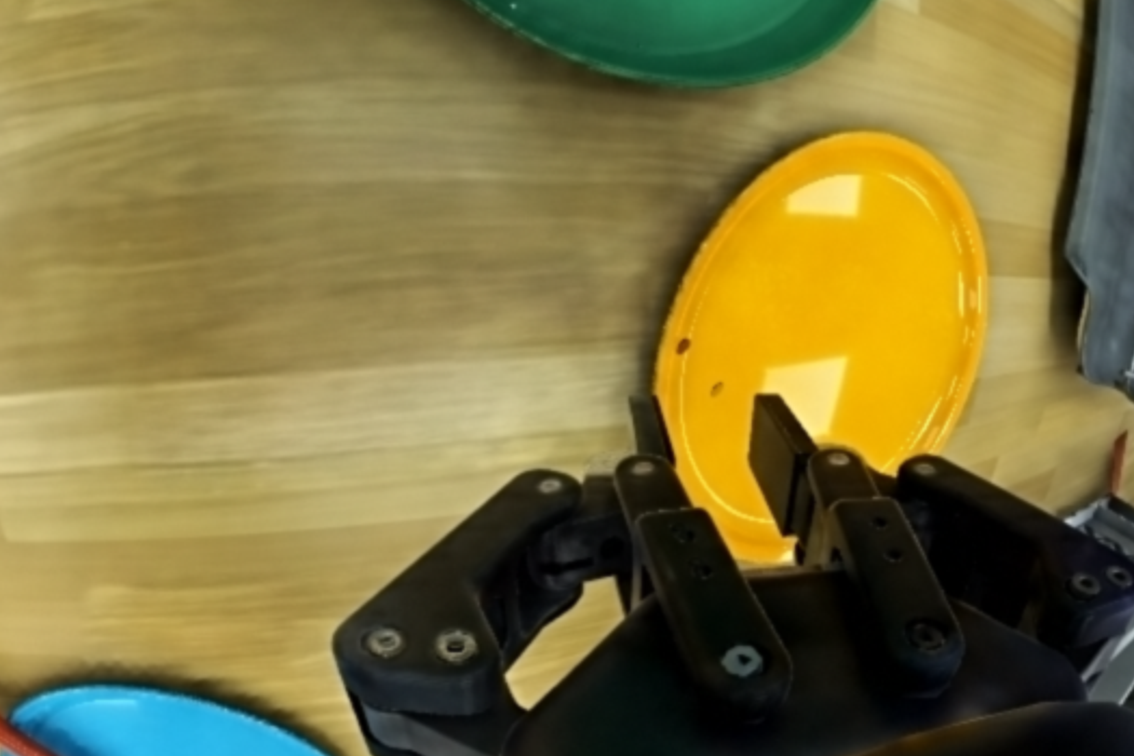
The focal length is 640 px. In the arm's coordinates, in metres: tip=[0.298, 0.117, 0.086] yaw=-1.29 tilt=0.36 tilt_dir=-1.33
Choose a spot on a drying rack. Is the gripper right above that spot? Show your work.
Drying rack: at (1126, 240)
Going straight down, the gripper lands at: (633, 370)
Offset right in the picture ≈ 0.316 m
Offset up in the picture ≈ 0.040 m
Picture right, in the arm's axes = (cos(yaw), sin(yaw)) = (cos(-1.29), sin(-1.29)) = (0.277, -0.961)
Picture up, in the arm's axes = (-sin(yaw), cos(yaw)) = (0.961, 0.277)
Move = offset right × picture right + offset up × picture up = 0.316 × (0.277, -0.961) + 0.040 × (0.961, 0.277) = (0.126, -0.293) m
New position = tip + move = (0.298, 0.117) + (0.126, -0.293) = (0.424, -0.176) m
Distance to move = √(0.126² + (-0.293)²) = 0.319 m
Lined up (within 0.02 m)? 0.319 ≥ 0.02, so no
